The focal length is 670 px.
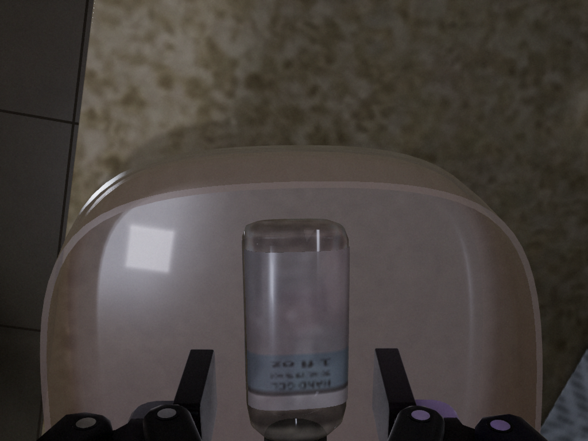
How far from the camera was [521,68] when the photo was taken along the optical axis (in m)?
0.231

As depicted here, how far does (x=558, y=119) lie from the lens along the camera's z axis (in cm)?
23.6

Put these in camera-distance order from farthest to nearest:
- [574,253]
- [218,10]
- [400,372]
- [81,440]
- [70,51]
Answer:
[70,51]
[574,253]
[218,10]
[400,372]
[81,440]

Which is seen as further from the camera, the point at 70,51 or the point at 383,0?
the point at 70,51

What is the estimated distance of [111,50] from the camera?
0.715 feet

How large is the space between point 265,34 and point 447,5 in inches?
2.43

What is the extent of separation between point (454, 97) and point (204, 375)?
12.5 centimetres

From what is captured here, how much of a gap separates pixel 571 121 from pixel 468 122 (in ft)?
0.122

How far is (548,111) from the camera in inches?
9.24

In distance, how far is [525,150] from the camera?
23.7 cm

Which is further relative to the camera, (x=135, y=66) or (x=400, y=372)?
(x=135, y=66)

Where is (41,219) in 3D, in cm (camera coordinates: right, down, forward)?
(-40.3, -0.1, 106.9)

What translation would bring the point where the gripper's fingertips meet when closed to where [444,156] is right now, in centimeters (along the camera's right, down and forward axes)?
(5.2, -7.2, 1.9)

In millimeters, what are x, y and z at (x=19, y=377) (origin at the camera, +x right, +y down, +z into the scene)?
(-462, 264, 1123)

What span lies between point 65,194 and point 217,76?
0.907 m

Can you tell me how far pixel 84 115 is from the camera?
22.2 centimetres

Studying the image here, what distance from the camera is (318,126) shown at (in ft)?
0.752

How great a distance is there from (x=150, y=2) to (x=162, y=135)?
43 millimetres

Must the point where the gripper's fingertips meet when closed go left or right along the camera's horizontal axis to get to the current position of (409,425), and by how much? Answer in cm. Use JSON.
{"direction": "right", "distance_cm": 2.7}

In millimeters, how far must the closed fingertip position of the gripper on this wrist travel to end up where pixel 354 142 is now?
81

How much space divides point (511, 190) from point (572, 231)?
0.095 feet

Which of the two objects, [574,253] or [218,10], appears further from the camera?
[574,253]

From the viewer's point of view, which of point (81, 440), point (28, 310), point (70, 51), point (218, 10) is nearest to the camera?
point (81, 440)

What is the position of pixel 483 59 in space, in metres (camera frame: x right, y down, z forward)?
(0.065, -0.055, 0.229)

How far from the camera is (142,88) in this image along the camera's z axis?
22.1cm

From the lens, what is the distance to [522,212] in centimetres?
24.2

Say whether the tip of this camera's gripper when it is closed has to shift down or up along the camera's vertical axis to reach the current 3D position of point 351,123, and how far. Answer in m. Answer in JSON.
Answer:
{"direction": "up", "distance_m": 0.083}
